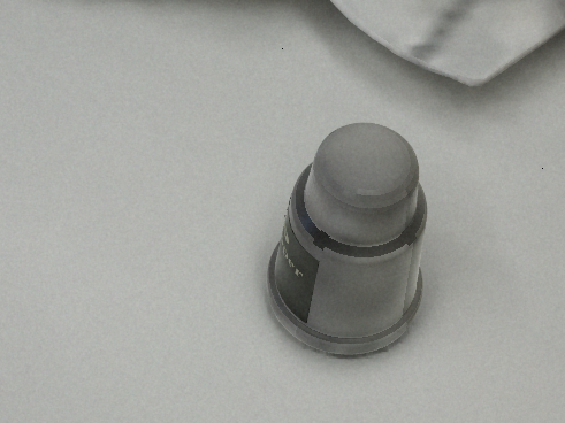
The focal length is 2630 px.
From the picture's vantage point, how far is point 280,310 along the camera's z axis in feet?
2.478

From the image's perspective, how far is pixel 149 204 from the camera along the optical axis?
78.1cm

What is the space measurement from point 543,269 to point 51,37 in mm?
168

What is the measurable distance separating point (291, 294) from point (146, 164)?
70mm

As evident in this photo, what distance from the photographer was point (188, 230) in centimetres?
77.7

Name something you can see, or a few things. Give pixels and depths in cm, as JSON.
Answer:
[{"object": "small grey shaker", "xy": [340, 282], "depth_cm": 72.9}]

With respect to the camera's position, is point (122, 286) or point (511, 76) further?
point (511, 76)

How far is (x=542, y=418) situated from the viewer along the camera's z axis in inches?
29.59

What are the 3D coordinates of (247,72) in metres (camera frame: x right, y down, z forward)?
(-0.011, -0.043, 0.810)

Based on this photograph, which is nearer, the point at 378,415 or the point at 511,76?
the point at 378,415

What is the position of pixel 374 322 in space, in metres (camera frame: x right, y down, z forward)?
(0.026, 0.032, 0.747)

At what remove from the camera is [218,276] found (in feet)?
2.523

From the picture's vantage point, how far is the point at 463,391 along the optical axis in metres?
0.755

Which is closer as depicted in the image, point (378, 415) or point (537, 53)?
point (378, 415)

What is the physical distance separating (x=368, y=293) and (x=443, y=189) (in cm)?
7.0

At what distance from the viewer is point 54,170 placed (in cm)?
78.5

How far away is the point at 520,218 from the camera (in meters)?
0.788

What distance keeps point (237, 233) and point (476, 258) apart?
7.1cm
